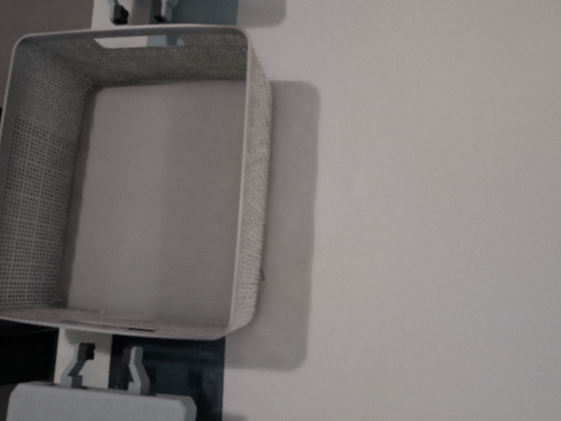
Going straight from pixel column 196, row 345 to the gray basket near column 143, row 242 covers 14.6 cm.
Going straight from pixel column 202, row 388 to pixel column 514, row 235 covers 39.8 cm.
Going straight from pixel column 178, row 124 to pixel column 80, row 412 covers 36.5 cm.
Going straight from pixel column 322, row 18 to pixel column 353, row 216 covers 25.9 cm.
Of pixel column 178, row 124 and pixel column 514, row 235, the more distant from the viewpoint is pixel column 178, row 124.
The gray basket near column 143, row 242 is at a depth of 73.8 cm.
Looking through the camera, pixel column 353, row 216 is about 68.9 cm away.
